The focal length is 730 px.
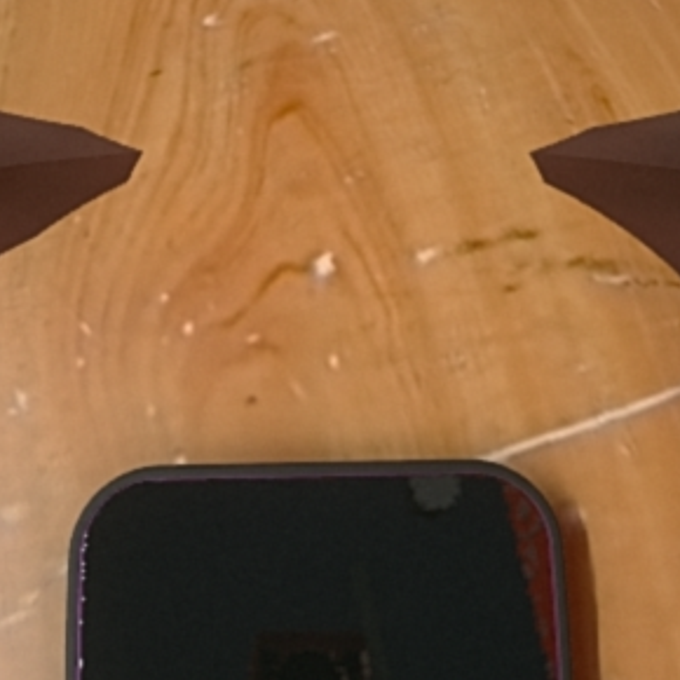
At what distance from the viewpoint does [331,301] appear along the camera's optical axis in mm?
132

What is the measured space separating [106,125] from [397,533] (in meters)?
0.111

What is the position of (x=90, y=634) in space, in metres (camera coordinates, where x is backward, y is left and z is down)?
(-0.094, 0.036, 0.041)

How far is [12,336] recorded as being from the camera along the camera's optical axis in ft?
0.432

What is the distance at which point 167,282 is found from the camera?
13.5 centimetres

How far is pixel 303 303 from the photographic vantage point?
13.2 cm

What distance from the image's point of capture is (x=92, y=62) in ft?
0.539

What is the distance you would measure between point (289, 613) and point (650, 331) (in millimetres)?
83

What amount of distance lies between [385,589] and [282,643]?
0.65 inches

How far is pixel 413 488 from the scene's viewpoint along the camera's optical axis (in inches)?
4.12

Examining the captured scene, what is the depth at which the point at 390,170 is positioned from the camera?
0.477 feet

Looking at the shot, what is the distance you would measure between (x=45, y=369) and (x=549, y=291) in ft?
0.309

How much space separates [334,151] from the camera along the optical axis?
0.148m

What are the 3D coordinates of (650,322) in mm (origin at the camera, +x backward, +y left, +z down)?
(-130, -58, -5)

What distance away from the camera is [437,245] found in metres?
0.137

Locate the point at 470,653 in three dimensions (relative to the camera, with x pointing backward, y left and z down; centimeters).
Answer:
(-9.4, -1.9, 4.3)
